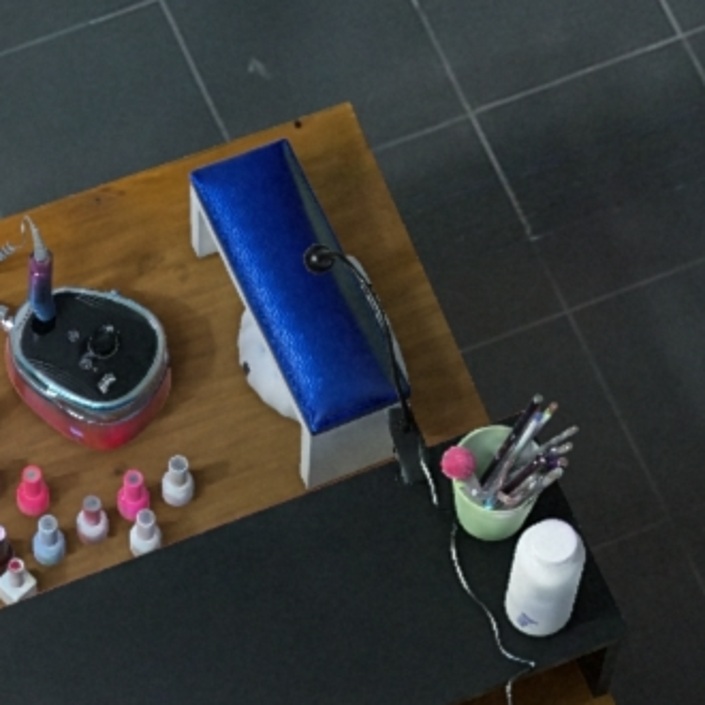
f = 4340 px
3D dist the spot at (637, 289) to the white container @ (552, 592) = 1.4 meters
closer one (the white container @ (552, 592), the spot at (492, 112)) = The white container @ (552, 592)
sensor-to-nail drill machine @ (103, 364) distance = 4.5 meters
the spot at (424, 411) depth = 4.6 meters
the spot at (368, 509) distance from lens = 4.3 meters
